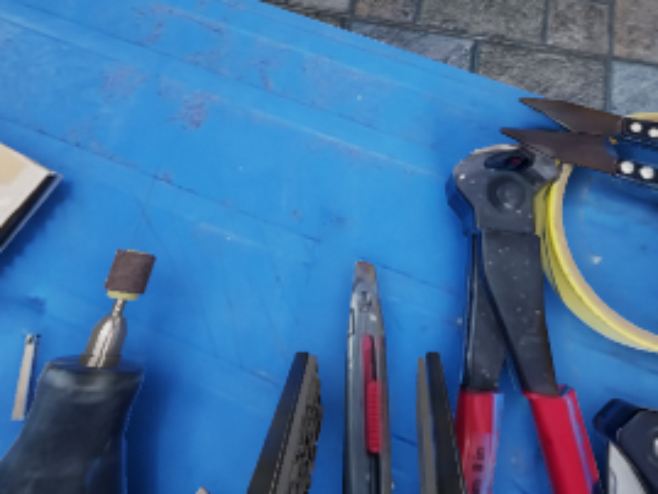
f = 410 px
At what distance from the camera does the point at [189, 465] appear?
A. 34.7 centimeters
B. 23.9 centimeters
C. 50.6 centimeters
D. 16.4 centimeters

D.

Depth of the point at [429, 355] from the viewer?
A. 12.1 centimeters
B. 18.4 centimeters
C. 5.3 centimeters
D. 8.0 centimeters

A.

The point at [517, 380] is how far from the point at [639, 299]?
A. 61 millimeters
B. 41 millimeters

A.

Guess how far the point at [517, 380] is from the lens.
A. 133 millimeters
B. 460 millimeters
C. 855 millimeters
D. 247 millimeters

A.

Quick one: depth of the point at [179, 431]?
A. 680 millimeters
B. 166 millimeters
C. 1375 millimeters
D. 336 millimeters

B.

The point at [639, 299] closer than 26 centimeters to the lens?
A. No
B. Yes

B.

